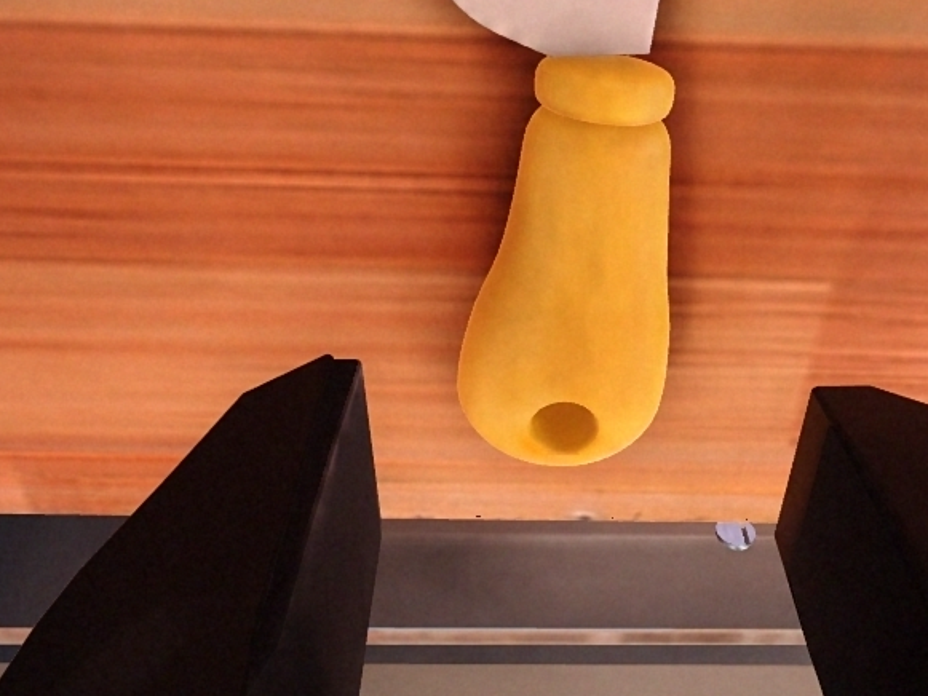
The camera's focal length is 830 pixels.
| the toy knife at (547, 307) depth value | 98 mm. |
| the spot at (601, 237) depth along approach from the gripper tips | 22 mm. |
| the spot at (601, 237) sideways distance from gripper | Right: 2 mm. |
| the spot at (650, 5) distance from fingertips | 48 mm. |
